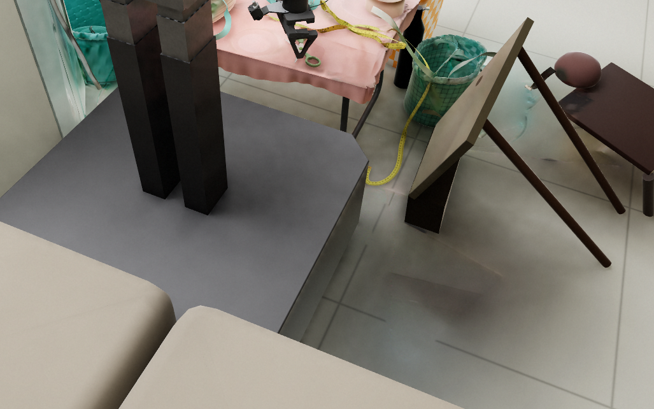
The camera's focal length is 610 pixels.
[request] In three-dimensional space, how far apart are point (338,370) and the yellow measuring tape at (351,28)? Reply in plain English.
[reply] In the real scene, point (338,370) and the yellow measuring tape at (351,28) are separated by 0.97 m, point to point.
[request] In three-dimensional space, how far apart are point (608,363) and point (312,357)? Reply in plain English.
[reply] In the real scene, point (608,363) and point (312,357) are separated by 0.81 m, point to point.
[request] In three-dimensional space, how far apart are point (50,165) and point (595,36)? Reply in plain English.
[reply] In the real scene, point (50,165) and point (595,36) are separated by 1.85 m, point to point.
